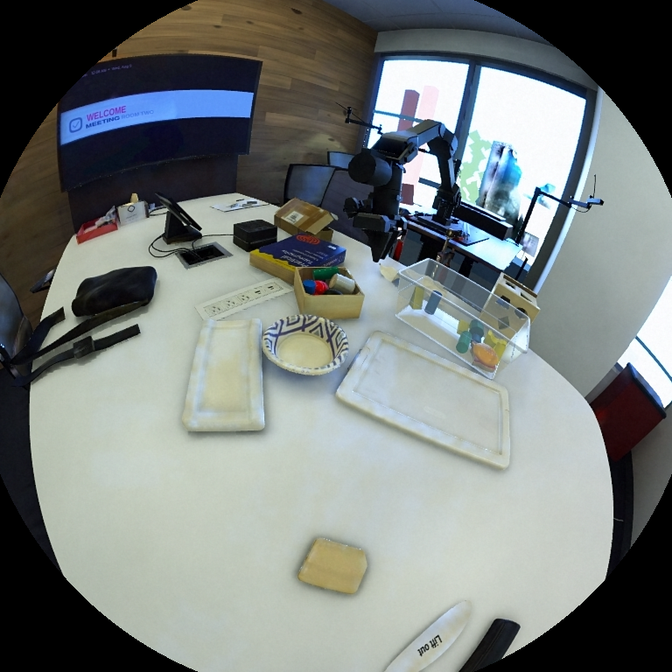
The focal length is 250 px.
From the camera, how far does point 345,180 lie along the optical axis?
3.960ft

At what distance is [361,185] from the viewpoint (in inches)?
45.65

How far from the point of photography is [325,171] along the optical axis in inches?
62.94

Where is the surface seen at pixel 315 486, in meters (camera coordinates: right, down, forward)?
(-0.026, 0.193, 0.281)

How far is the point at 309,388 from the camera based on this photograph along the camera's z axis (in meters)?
0.399

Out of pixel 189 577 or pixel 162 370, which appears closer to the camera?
pixel 189 577

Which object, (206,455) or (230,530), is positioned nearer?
(230,530)

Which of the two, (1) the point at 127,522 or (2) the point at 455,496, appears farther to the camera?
(2) the point at 455,496

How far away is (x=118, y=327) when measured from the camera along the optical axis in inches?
16.08

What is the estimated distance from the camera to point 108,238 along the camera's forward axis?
76.5 cm

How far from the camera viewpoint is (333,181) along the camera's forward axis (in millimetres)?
1238

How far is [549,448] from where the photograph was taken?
1.152 ft

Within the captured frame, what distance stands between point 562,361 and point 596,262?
2.414ft

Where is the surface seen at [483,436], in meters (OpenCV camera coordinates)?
(0.259, 0.176, 0.362)

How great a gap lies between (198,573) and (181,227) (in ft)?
3.230

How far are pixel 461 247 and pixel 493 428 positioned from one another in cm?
58.4

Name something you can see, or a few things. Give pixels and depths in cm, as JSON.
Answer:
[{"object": "clear plastic box", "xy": [479, 311], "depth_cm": 59.4}, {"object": "black bag", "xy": [97, 295], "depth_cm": 38.5}, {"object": "red tray", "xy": [109, 227], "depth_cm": 80.3}, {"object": "off-white rectangular slab", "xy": [383, 392], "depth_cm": 41.0}]

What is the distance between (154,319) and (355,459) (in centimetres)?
49.2
